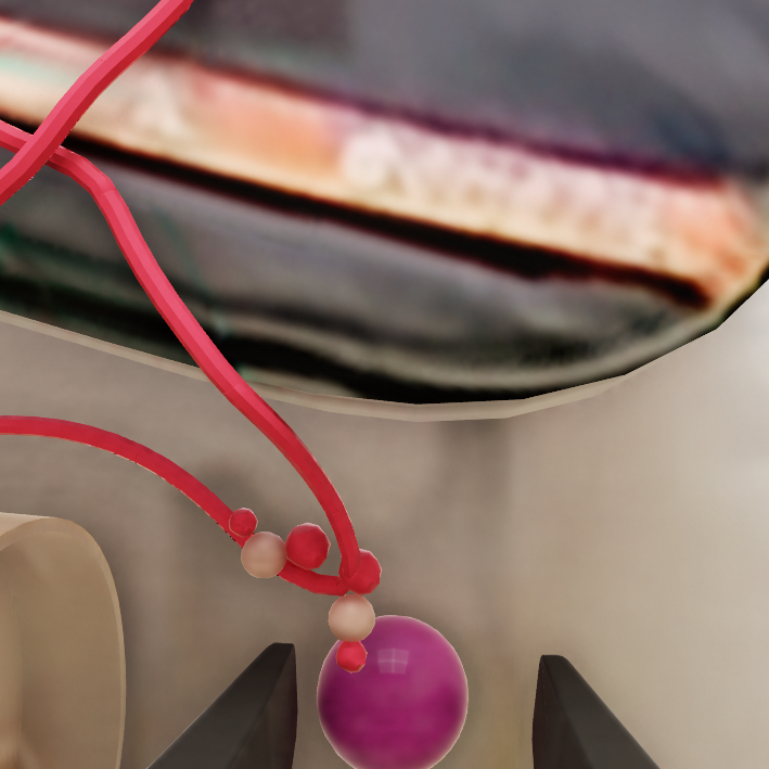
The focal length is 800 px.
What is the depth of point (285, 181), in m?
0.071
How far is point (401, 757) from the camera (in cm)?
9.7
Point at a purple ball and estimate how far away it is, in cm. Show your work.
Location: (368, 712)
Endpoints: (327, 738), (459, 659)
Apparent size = sqrt((459 - 327)^2 + (738 - 659)^2) = 154 px
Actual size: about 1.9 cm
Distance = focal length * actual size / apparent size = 800 * 1.9 / 154 = 9.9 cm
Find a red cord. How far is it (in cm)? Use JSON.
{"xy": [43, 144], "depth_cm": 6.4}
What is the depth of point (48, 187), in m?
0.069
